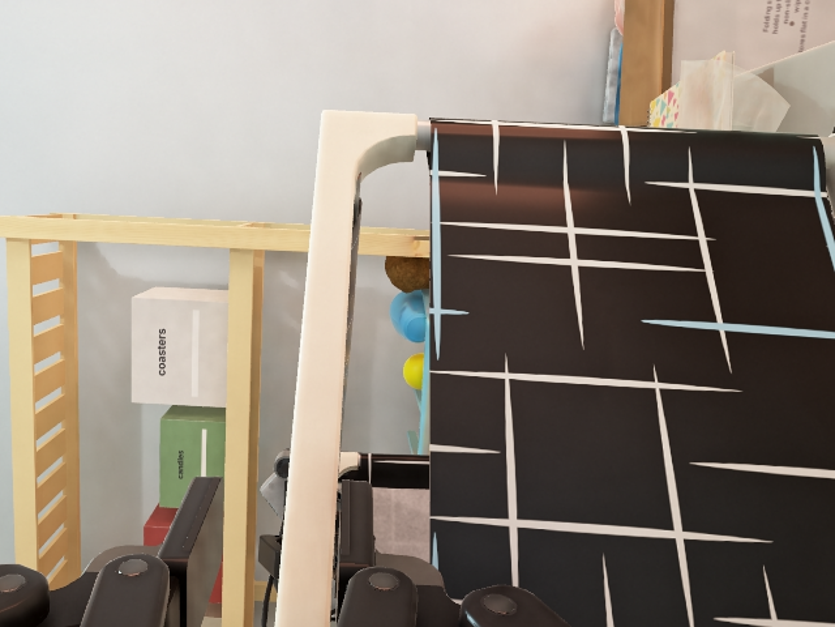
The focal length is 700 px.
**How much do the fingers need to go left or right to get in line with pixel (819,480)? Measure in centimeters.**
right 14.9

**which way in the cam pic up or down so the jaws face pixel (806,355)**
up

**Does pixel (589,466) lie closer than 13 cm to the tips of the claw? Answer yes or no.**
yes

**Sideways adjustment for pixel (806,355)? Measure in centimeters.**
right 15.6

